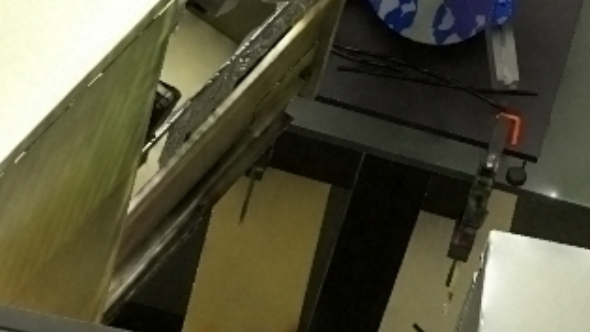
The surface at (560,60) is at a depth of 15.0ft.
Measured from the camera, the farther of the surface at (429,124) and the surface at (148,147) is the surface at (429,124).
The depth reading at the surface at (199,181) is 13.1ft.
